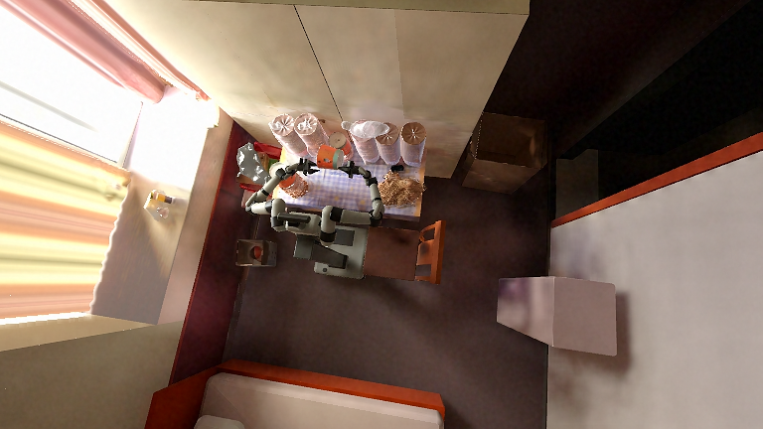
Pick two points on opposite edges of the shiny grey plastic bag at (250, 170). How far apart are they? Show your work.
Physical size ≈ 35.4 cm
Endpoints: (239, 149), (258, 183)
Size in the image = sqrt((258 - 239)^2 + (183 - 149)^2) = 39 px
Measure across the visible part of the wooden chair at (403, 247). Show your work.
Physical size ≈ 42.8 cm
Endpoints: (401, 279), (405, 229)
Size in the image = sqrt((405 - 401)^2 + (279 - 229)^2) = 50 px
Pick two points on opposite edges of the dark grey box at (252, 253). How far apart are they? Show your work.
Physical size ≈ 36.8 cm
Endpoints: (237, 253), (277, 253)
Size in the image = 277 - 237 = 40 px
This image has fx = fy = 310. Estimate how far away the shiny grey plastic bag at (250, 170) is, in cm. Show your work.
Distance from the camera = focal length * physical size / size in the image = 310 * 35.4 / 39 = 281.4 cm
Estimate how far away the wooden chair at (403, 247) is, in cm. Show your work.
Distance from the camera = focal length * physical size / size in the image = 310 * 42.8 / 50 = 265.4 cm
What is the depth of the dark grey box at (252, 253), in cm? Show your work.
Distance from the camera = focal length * physical size / size in the image = 310 * 36.8 / 40 = 285.2 cm
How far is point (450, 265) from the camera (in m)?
3.00
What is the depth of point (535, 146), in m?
2.60
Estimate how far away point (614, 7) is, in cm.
169.3
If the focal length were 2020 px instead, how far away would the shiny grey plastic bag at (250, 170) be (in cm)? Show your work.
Distance from the camera = focal length * physical size / size in the image = 2020 * 35.4 / 39 = 1833.5 cm
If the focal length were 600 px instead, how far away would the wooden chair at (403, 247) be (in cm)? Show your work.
Distance from the camera = focal length * physical size / size in the image = 600 * 42.8 / 50 = 513.6 cm
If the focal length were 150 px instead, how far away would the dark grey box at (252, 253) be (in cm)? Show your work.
Distance from the camera = focal length * physical size / size in the image = 150 * 36.8 / 40 = 138.0 cm
